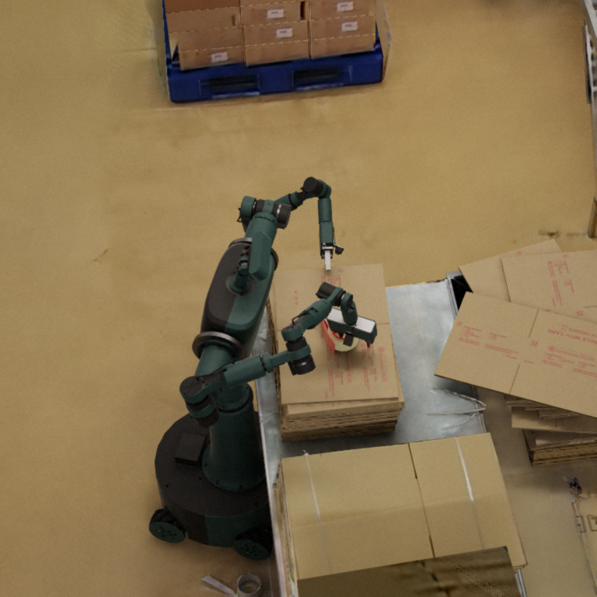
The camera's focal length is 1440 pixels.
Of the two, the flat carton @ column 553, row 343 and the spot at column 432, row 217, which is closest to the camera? The flat carton @ column 553, row 343.
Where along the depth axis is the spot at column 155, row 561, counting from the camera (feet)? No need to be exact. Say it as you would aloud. Seventeen feet.
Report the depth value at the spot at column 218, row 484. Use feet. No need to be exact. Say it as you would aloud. Seventeen feet.
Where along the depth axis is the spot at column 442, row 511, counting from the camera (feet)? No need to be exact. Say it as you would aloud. Fourteen feet.
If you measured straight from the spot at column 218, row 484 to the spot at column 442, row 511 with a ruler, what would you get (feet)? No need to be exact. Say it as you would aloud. Four feet.
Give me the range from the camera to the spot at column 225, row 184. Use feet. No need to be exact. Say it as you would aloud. Twenty-one feet.
